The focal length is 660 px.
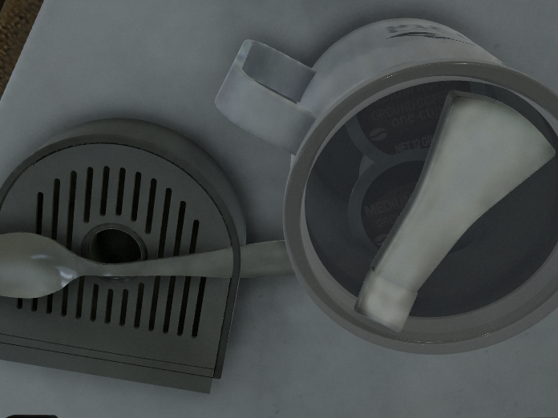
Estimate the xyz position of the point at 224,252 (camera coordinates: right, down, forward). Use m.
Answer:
(-0.023, 0.018, 0.278)

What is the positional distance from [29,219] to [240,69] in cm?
13.4

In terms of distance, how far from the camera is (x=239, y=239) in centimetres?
27.9

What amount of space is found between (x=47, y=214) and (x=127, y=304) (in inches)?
2.03

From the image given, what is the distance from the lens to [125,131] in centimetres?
26.8

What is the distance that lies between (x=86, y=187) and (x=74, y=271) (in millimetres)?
36

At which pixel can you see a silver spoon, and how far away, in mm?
(1,270), 285 mm

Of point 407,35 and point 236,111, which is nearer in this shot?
point 236,111

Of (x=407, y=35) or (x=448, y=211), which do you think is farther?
(x=407, y=35)

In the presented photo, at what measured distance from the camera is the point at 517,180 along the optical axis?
0.183 m

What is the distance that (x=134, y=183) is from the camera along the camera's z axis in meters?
0.270

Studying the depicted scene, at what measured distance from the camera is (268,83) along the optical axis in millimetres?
248

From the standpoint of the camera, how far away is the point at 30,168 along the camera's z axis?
26.9cm

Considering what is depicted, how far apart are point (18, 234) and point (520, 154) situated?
198mm

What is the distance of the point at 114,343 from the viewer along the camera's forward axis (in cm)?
30.0

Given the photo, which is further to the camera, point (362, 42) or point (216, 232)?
point (216, 232)

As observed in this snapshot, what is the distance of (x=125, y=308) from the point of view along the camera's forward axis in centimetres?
30.7

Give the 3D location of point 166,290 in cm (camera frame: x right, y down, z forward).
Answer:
(-4.8, 3.5, 28.8)
